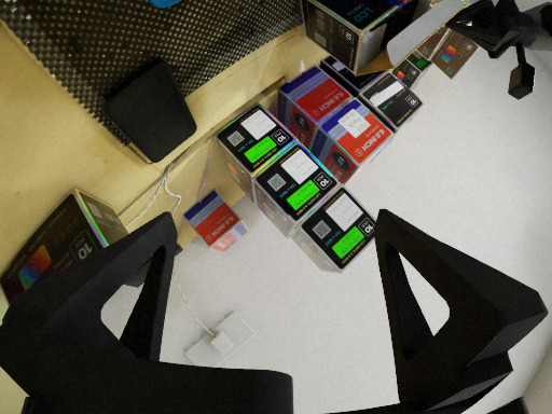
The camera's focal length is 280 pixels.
- Does the camera see the open cardboard carton at (356, 42) at a greater distance than the red-blue box at (354, 150)? Answer in JSON.
- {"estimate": false}
- Does the camera see the black box at (278, 202) at a greater distance than pixel (142, 147)? Answer in JSON.
- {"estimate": true}
- Does the camera see pixel (249, 140) at a greater distance than pixel (140, 306)? Answer in JSON.
- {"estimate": true}
- Does the camera see pixel (314, 163) at a greater distance than pixel (367, 61)? Answer in JSON.
- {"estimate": true}
- Need depth of pixel (470, 31) from the camera. Answer in mm. Answer in JSON.
- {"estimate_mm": 262}
- I'd like the distance from the camera to pixel (536, 27). Answer in mm. Answer in JSON.
- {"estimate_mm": 221}
